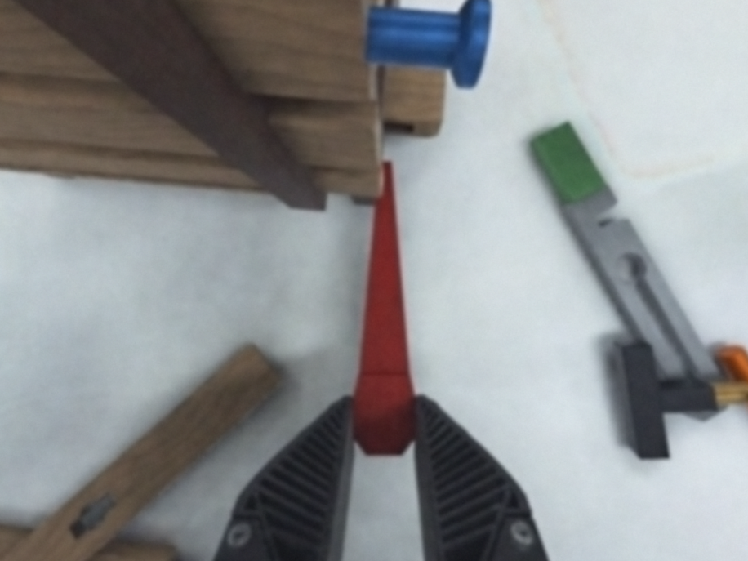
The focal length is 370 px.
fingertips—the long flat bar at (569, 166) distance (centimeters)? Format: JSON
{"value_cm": 13.4}
